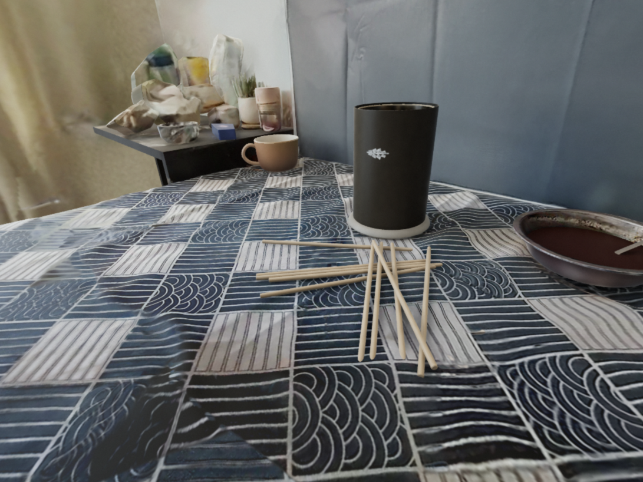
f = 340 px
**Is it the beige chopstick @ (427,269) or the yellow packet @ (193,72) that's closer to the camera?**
The beige chopstick.

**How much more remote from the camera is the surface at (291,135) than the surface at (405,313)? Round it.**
~20 inches.

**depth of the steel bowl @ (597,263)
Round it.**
~13 inches.

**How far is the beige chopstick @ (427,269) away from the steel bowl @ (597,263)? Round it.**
~7 inches.

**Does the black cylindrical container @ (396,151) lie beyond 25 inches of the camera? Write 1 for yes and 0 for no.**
0

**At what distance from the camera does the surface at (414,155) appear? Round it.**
~16 inches.

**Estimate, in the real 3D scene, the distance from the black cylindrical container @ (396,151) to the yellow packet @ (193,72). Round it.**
~36 inches.

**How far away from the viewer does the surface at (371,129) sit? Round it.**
~16 inches.

